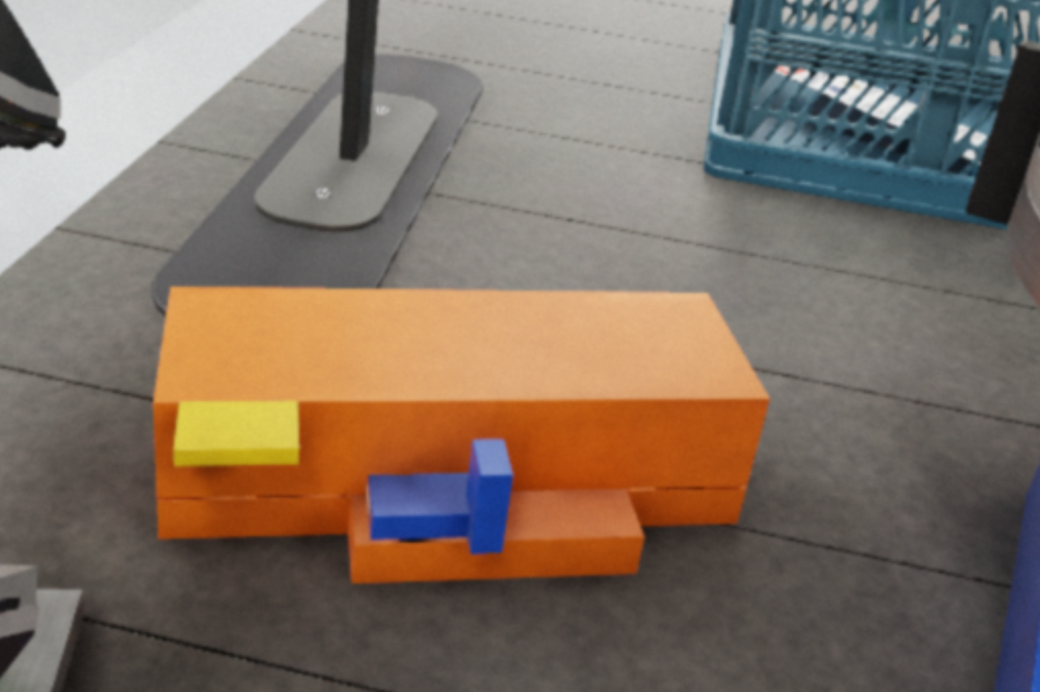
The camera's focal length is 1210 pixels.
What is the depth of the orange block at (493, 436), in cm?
31.1
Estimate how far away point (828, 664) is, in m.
0.30
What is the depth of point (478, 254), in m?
0.46
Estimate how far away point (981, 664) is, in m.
0.30
